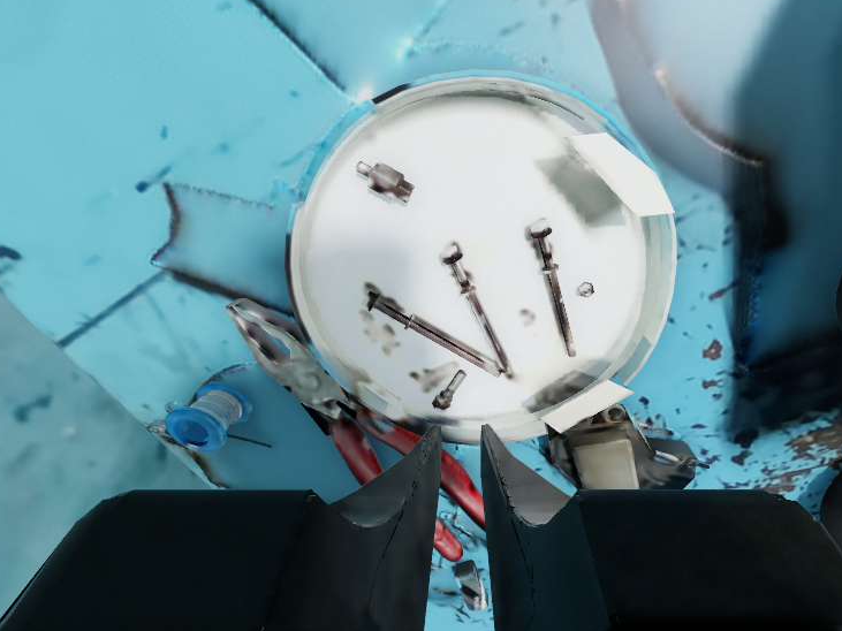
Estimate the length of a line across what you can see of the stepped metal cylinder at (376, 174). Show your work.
Real span ≈ 2.5 cm
Endpoints: (357, 164), (411, 195)
Span in the image = √((411 − 357)² + (195 − 164)²) = 62 px
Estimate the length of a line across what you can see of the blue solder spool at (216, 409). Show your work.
Real span ≈ 3.7 cm
Endpoints: (214, 382), (219, 448)
Span in the image = √((219 − 214)² + (448 − 382)²) = 66 px
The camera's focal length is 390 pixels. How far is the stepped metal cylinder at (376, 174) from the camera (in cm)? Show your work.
Distance = focal length × real span / span in the image = 390 × 2.5 / 62 = 15.7 cm
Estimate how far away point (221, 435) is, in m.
0.199
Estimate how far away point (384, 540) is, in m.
0.060
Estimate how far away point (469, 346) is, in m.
0.195
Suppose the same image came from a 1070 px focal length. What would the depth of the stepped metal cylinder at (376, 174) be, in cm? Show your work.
Distance = focal length × real span / span in the image = 1070 × 2.5 / 62 = 43.1 cm
